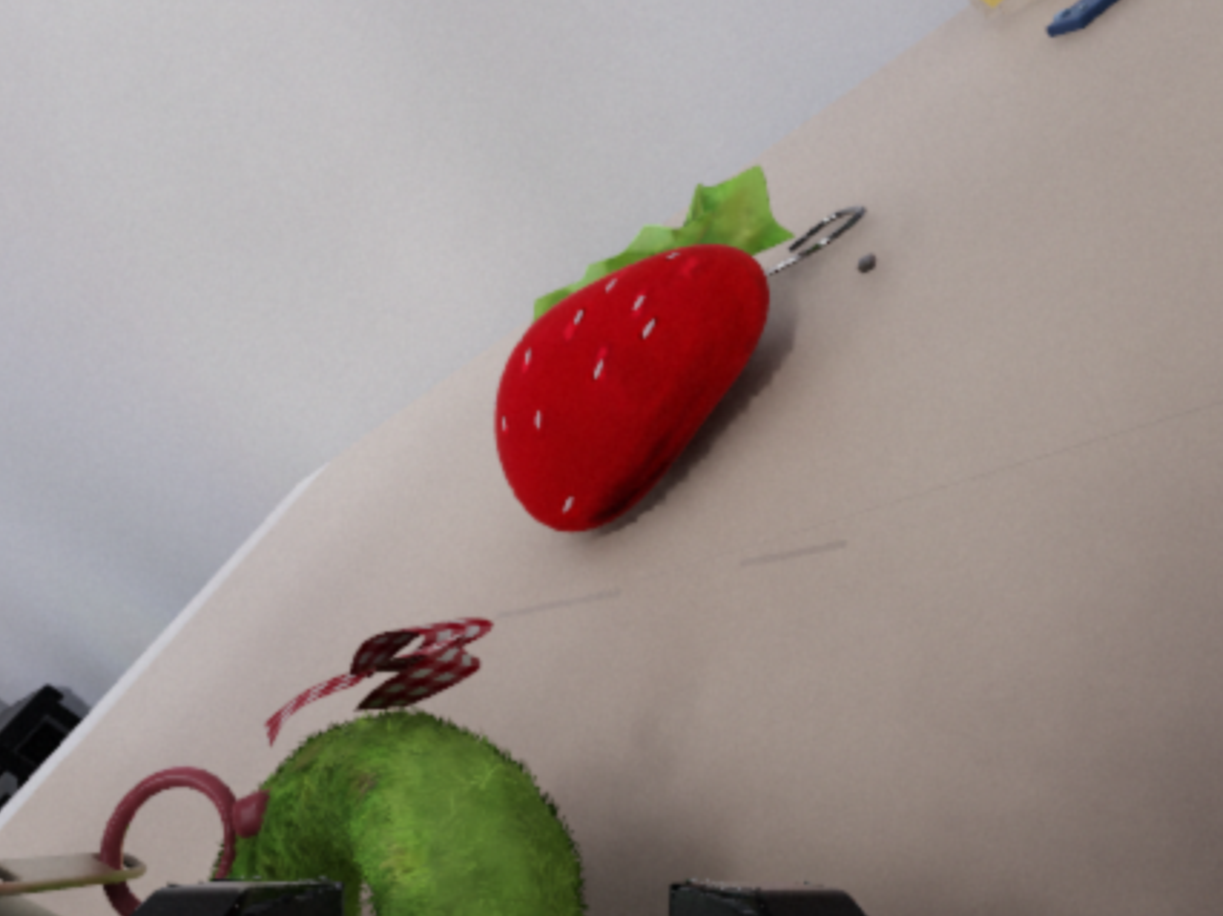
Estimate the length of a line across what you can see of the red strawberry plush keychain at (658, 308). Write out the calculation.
Physical size ~ 13.0 cm
Endpoints: (516, 496), (763, 172)
Apparent size = sqrt((763 - 516)**2 + (496 - 172)**2) = 407 px
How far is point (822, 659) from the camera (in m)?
0.127
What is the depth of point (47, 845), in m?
0.414
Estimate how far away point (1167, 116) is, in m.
0.178
